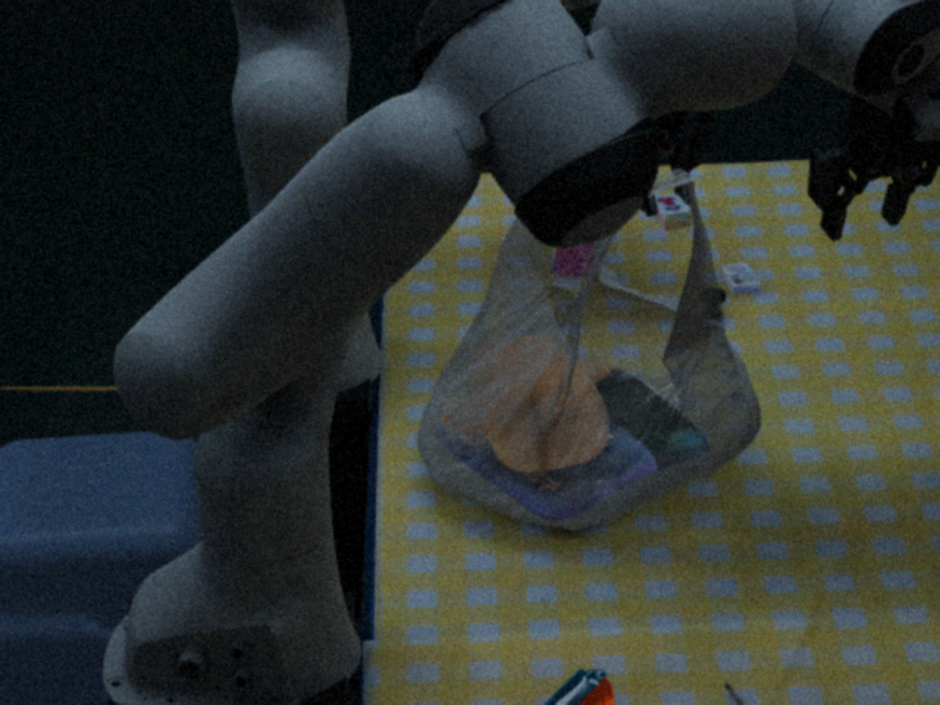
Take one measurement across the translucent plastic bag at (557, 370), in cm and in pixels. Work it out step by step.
Actual span ≈ 31.1 cm
Edges: (424, 410), (723, 321)
Apparent span = √((723 − 424)² + (410 − 321)²) = 312 px
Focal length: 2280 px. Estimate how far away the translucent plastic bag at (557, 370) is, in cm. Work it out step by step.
Depth = focal length × actual span ÷ apparent span = 2280 × 31.1 ÷ 312 = 227.3 cm
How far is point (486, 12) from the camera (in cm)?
162.7
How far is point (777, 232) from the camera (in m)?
2.689
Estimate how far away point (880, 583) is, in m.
2.084
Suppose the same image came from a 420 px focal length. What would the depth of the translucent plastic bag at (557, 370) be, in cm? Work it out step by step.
Depth = focal length × actual span ÷ apparent span = 420 × 31.1 ÷ 312 = 41.9 cm
